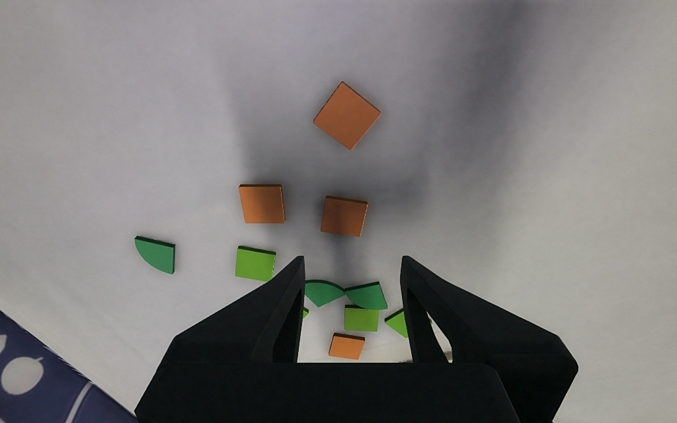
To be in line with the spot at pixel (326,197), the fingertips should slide 14 millimeters to the left.
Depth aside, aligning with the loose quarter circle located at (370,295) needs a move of 17 millimeters to the right and 78 millimeters down.
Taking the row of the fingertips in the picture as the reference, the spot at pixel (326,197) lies above it.
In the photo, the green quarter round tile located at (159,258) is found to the left of the gripper.
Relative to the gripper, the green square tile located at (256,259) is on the left.
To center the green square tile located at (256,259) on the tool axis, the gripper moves 63 millimeters to the left and 45 millimeters down.
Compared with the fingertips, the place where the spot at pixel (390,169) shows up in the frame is higher.
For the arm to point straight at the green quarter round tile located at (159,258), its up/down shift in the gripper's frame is 46 millimeters down.
